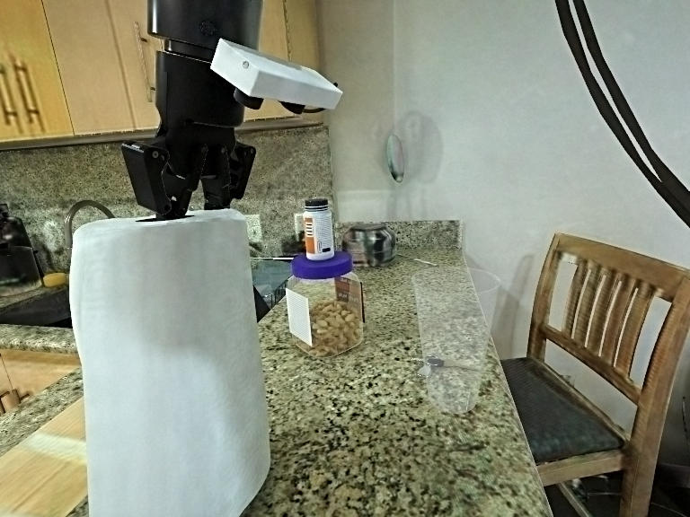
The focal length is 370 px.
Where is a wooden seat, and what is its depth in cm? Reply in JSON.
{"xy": [569, 429], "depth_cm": 91.1}
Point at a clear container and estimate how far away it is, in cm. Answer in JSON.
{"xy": [455, 315], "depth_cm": 44.4}
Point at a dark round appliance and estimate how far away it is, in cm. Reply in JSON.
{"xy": [383, 251], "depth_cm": 116.1}
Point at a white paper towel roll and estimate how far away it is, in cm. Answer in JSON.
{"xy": [171, 340], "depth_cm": 29.3}
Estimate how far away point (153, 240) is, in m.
0.283
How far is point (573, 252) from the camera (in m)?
1.114
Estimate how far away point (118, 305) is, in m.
0.284
